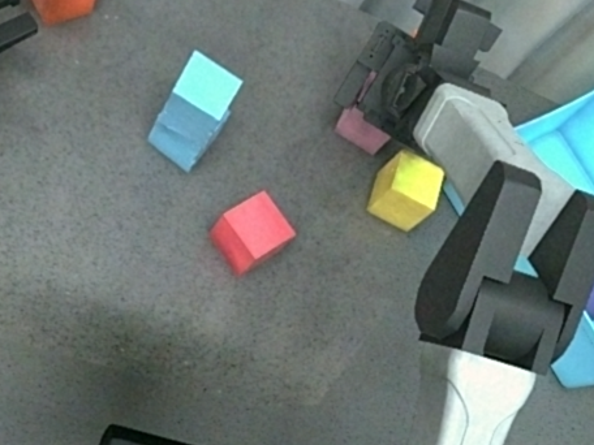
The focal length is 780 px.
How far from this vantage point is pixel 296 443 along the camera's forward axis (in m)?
0.826

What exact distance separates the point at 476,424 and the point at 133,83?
0.589 meters

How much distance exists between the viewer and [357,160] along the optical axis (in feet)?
3.310

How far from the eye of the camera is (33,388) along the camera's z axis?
2.423 ft

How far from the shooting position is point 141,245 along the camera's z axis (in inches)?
33.34

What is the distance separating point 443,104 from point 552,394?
470 mm

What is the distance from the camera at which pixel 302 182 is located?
963 millimetres

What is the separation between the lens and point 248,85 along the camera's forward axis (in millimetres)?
989

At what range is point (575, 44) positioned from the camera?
3.710 ft

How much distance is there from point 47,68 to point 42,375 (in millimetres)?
359

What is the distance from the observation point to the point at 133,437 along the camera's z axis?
365 millimetres

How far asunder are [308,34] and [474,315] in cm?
62.3

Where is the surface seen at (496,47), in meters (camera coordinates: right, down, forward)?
(0.267, -0.234, 1.136)

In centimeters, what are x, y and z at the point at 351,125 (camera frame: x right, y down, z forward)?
(6.3, -11.7, 99.4)
